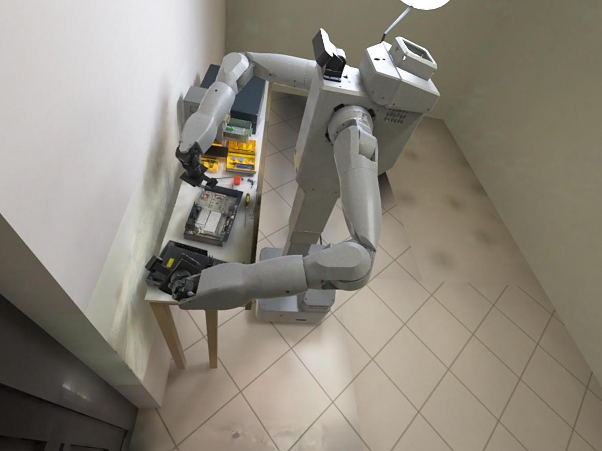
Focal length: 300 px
Of the point at (227, 238) and the point at (353, 90), the one in front from the camera's view is the point at (353, 90).
Of the point at (385, 59) and the point at (223, 290), the one in front from the camera's view is the point at (223, 290).
Of the point at (296, 288) and the point at (328, 118), the one in front from the camera's view is the point at (296, 288).
The distance from the camera to the point at (400, 71) is 0.95 metres.
Going straight from the point at (223, 290) to the point at (385, 59) covers 0.88 metres.
Measured in 3D, the distance from the point at (227, 238) to the point at (353, 90) is 0.73 metres.
